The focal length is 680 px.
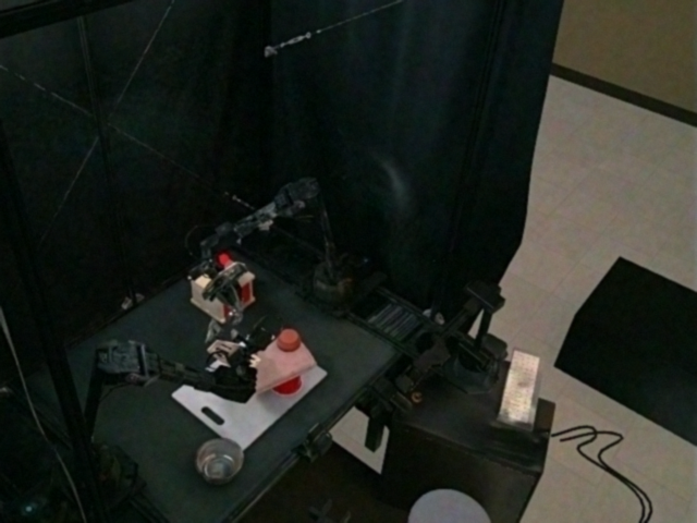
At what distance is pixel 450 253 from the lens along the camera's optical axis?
202.1cm

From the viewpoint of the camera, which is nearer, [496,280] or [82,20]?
[82,20]

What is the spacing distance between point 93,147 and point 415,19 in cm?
89.3

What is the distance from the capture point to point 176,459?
1.752 meters

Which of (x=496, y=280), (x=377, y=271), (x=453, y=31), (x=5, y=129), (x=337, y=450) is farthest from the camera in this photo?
(x=337, y=450)

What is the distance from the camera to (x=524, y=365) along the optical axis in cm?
241.1

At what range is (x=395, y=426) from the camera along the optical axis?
2236 mm

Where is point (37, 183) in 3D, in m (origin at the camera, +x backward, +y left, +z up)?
(-1.677, 0.768, 0.192)

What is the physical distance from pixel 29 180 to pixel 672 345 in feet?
8.122

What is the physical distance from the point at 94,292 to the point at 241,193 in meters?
0.613

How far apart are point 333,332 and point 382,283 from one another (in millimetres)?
344

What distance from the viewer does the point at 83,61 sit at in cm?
162.4

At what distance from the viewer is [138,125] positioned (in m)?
1.852

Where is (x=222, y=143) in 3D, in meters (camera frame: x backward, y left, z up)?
(-2.162, 0.400, 0.376)

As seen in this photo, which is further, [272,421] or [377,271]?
[377,271]

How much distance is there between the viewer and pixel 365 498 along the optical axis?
2.547 metres

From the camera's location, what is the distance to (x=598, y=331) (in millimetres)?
2878
